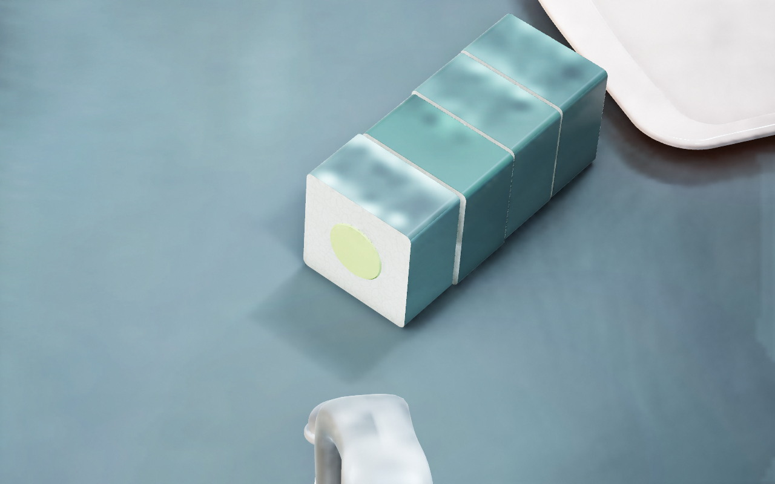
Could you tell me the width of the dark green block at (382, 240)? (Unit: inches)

2.0 inches

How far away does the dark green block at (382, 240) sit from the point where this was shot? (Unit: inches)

29.7 inches

